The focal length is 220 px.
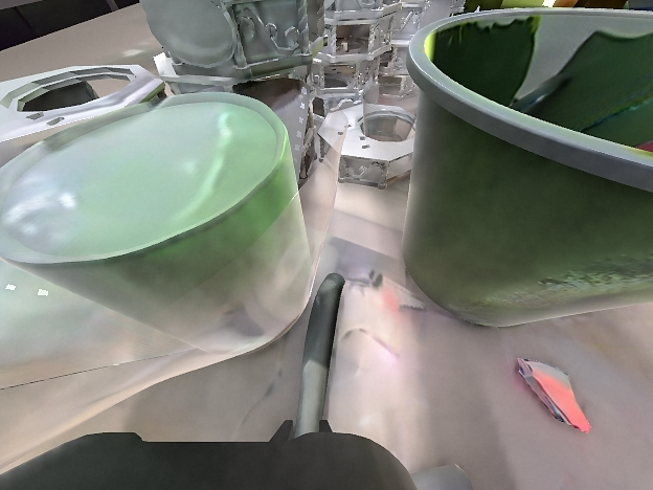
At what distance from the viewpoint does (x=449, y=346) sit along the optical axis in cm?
14.6

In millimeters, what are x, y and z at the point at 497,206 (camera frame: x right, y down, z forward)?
(59, -13, 75)

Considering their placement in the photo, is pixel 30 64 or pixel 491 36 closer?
pixel 491 36

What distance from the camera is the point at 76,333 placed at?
0.333 ft

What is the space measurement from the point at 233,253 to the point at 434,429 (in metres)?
0.143

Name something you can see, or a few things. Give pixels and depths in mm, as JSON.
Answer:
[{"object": "translucent green cup", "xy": [87, 311], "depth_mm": 110}, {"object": "pink scrap", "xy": [537, 378], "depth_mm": 130}]

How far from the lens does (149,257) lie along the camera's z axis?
59 millimetres

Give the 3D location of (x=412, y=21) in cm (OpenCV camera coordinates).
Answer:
(11.7, -30.1, 29.5)

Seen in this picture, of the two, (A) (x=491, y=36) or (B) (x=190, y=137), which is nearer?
(B) (x=190, y=137)

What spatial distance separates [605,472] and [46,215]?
26.4cm

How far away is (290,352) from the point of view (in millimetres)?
147

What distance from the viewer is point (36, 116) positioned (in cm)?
11.7

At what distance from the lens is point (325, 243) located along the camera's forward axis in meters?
0.199

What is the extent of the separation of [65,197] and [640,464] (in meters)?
0.282

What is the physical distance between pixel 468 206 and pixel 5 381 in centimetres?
16.7

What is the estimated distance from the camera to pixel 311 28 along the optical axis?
17.9 cm

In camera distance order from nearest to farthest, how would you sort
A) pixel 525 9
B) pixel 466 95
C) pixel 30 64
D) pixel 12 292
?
pixel 466 95, pixel 12 292, pixel 525 9, pixel 30 64

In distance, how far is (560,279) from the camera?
3.14 inches
